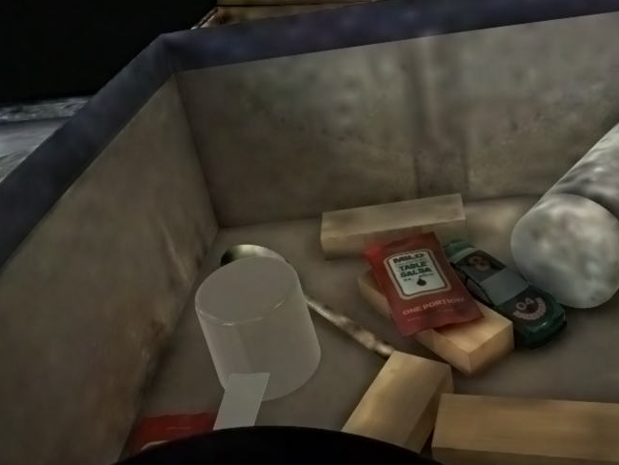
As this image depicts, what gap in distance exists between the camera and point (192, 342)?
1.185ft

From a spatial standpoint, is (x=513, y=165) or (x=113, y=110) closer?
(x=113, y=110)

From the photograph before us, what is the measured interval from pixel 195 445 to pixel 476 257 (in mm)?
164

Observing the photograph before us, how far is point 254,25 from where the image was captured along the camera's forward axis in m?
0.377

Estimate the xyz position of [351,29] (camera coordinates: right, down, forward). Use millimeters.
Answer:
(21, -101, 371)

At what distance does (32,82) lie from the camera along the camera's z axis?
937mm

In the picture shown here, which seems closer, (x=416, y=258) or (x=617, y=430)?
(x=617, y=430)

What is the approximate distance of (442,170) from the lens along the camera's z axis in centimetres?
40.1

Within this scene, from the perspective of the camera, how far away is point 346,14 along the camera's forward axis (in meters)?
0.368

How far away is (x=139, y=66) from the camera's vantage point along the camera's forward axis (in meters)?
0.365

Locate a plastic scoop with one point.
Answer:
[268,365]

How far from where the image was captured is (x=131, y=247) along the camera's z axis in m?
0.344

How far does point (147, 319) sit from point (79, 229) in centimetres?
5.8

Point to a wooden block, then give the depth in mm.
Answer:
(469, 434), 264 mm

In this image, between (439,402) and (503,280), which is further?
(503,280)

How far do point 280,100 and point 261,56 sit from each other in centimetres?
2.5

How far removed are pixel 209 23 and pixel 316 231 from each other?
447 mm

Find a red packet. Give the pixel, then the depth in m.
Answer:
[437,294], 0.318 m

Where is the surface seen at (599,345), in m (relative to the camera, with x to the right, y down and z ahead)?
(0.119, 0.046, 0.304)

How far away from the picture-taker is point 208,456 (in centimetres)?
22.3

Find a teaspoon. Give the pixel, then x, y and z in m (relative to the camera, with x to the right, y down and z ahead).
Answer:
(369, 340), at (0.027, 0.047, 0.330)
